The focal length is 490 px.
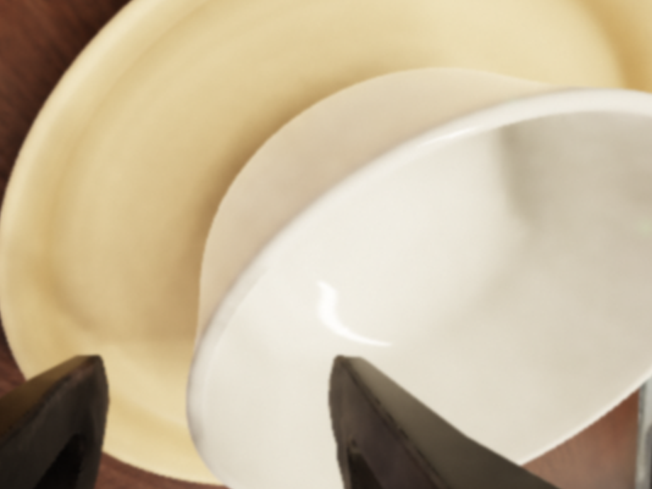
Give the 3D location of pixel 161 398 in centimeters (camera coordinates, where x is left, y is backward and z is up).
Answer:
(6.0, -17.1, -5.6)

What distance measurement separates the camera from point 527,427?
149 mm

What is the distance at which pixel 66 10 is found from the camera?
4.18 inches

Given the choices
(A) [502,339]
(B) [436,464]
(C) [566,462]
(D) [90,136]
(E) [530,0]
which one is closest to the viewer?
(B) [436,464]

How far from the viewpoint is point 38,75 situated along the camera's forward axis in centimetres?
11.1

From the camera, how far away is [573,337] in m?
0.147

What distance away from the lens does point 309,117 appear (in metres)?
0.102

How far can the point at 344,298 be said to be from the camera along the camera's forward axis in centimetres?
16.4

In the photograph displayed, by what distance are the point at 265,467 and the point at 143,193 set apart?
0.258ft

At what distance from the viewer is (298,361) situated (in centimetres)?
15.8

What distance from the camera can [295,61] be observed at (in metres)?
0.124

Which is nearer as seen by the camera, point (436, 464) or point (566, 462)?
point (436, 464)

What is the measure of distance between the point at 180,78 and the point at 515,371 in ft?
0.409

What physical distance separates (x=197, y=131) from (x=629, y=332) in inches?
4.74

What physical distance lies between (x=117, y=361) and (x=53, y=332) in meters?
0.030

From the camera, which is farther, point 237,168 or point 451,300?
point 451,300

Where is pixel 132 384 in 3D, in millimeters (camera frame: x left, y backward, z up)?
(67, -162, -49)
